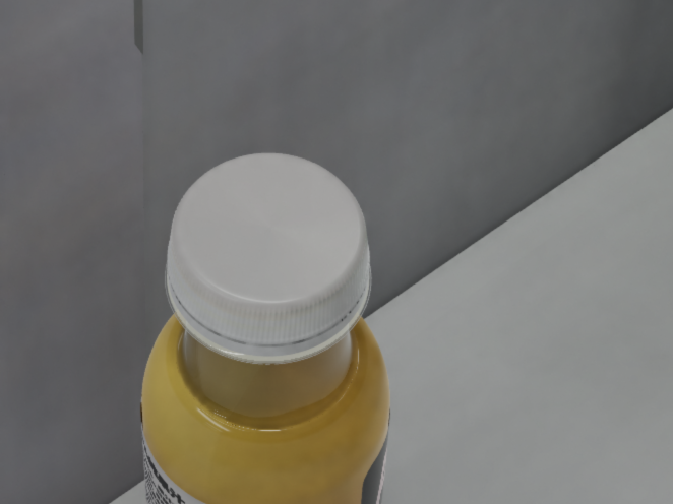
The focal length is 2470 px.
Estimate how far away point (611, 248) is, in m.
0.708
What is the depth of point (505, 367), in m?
0.682
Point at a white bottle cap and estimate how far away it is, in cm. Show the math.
Location: (292, 245)
Edge pixels: (268, 153), (268, 356)
Size in pixels = 356 - 153 = 203 px
Physical size: about 4.0 cm
Distance = focal length * physical size / size in pixels = 2470 * 4.0 / 203 = 48.7 cm
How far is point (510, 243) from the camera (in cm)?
70.8
